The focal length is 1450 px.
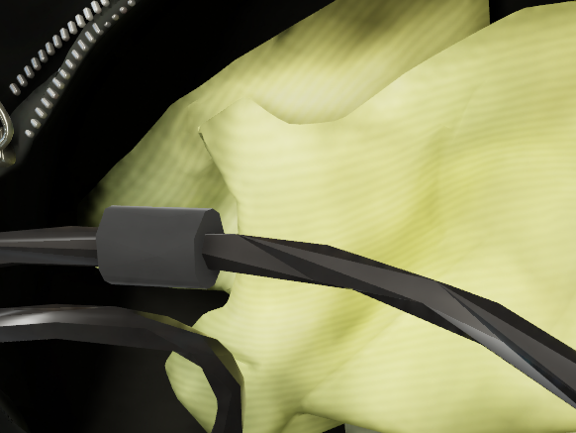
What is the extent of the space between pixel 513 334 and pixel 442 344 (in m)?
0.175

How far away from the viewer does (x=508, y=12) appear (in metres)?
0.388

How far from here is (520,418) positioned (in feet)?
1.107

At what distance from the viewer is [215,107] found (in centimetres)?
32.0

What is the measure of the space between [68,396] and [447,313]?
9.48 inches

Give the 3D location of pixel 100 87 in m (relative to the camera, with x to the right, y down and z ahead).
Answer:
(-0.051, -0.035, 0.396)

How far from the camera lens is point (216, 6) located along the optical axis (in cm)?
39.7

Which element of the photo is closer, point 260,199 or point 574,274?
point 260,199

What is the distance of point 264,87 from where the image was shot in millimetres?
323

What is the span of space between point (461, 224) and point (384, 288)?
170 millimetres

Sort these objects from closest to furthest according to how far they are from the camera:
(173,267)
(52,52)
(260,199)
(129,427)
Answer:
(173,267)
(52,52)
(260,199)
(129,427)

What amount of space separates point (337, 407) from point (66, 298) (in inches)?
4.10

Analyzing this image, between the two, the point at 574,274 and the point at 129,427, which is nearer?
the point at 574,274

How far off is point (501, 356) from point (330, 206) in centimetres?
15.0

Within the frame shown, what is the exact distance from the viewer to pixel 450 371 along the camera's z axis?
332 millimetres

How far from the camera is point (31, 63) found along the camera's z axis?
0.279 meters

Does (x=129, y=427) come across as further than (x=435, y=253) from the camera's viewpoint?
Yes

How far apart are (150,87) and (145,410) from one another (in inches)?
3.43

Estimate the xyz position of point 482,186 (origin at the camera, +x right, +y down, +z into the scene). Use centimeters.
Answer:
(4.5, -0.7, 33.8)

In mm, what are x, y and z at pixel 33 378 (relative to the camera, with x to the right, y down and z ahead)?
(-69, 44, 396)

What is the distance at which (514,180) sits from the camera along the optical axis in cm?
33.9

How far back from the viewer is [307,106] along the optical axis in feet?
1.082

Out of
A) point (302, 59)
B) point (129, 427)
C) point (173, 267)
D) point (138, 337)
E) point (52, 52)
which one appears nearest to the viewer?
point (173, 267)
